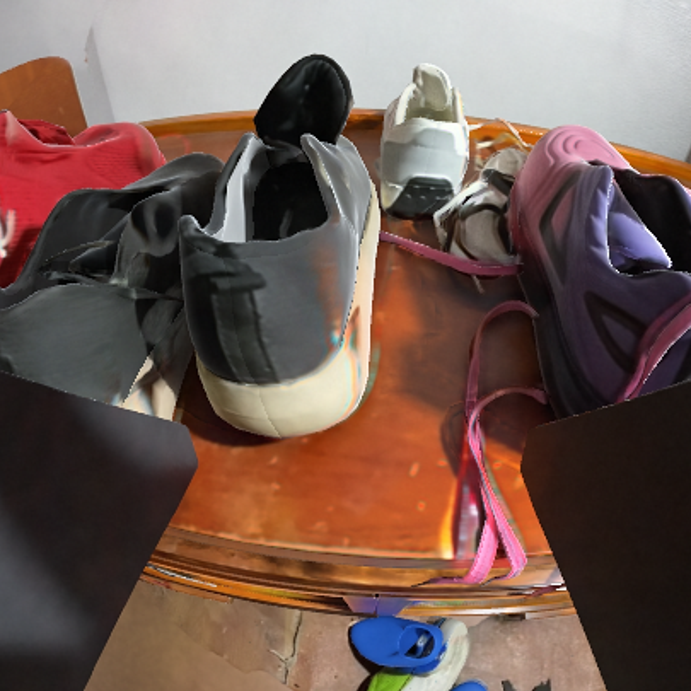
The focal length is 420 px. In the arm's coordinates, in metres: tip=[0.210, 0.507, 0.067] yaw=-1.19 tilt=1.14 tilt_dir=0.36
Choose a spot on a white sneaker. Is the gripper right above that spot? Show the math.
White sneaker: at (418, 174)
Going straight down, the gripper lands at: (361, 553)
Error right in the picture ~ 0.036 m
Error up in the picture ~ 0.253 m
Picture right, in the arm's axes = (cos(yaw), sin(yaw)) = (cos(-1.19), sin(-1.19)) = (0.372, -0.928)
Picture up, in the arm's axes = (-sin(yaw), cos(yaw)) = (0.928, 0.372)
Move = error right * picture right + error up * picture up = 0.036 * (0.372, -0.928) + 0.253 * (0.928, 0.372) = (0.248, 0.061) m
Goal = tip + move = (0.210, 0.507) + (0.248, 0.061) = (0.458, 0.568) m
Distance to move = sqrt(0.248**2 + 0.061**2) = 0.255 m
Lined up (within 0.02 m)? 0.255 >= 0.02, so no
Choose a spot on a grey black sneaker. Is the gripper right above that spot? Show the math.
Grey black sneaker: at (282, 299)
Going straight down, the gripper lands at: (361, 553)
Error right in the picture ~ -0.031 m
Error up in the picture ~ 0.074 m
Picture right, in the arm's axes = (cos(yaw), sin(yaw)) = (cos(-1.19), sin(-1.19)) = (0.372, -0.928)
Picture up, in the arm's axes = (-sin(yaw), cos(yaw)) = (0.928, 0.372)
Move = error right * picture right + error up * picture up = -0.031 * (0.372, -0.928) + 0.074 * (0.928, 0.372) = (0.057, 0.056) m
Goal = tip + move = (0.210, 0.507) + (0.057, 0.056) = (0.267, 0.563) m
Distance to move = sqrt(0.057**2 + 0.056**2) = 0.080 m
Lined up (within 0.02 m)? 0.080 >= 0.02, so no
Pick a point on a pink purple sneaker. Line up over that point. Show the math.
Pink purple sneaker: at (589, 278)
Going straight down, the gripper lands at: (361, 553)
Error right in the picture ~ 0.113 m
Error up in the picture ~ 0.112 m
Picture right, in the arm's axes = (cos(yaw), sin(yaw)) = (cos(-1.19), sin(-1.19)) = (0.372, -0.928)
Picture up, in the arm's axes = (-sin(yaw), cos(yaw)) = (0.928, 0.372)
Move = error right * picture right + error up * picture up = 0.113 * (0.372, -0.928) + 0.112 * (0.928, 0.372) = (0.146, -0.063) m
Goal = tip + move = (0.210, 0.507) + (0.146, -0.063) = (0.356, 0.444) m
Distance to move = sqrt(0.146**2 + (-0.063)**2) = 0.159 m
Lined up before the move (within 0.02 m)? 0.159 >= 0.02, so no
